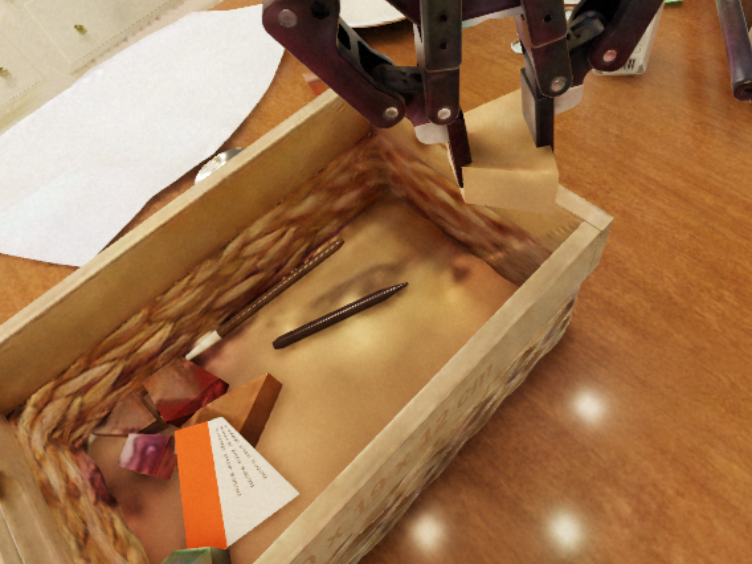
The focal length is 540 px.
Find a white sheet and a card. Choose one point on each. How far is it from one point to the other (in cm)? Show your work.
White sheet: pixel (44, 164), depth ≈ 51.1 cm
Card: pixel (216, 482), depth ≈ 30.6 cm
Offset in the image plane ≈ 31.3 cm
Depth offset = 51.1 - 30.6 = 20.5 cm
Total distance = √(offset in the image plane² + depth offset²) = √(31.3² + 20.5²) = 37.4 cm
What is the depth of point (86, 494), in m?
0.31
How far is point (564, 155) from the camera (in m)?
0.45
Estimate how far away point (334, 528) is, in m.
0.22
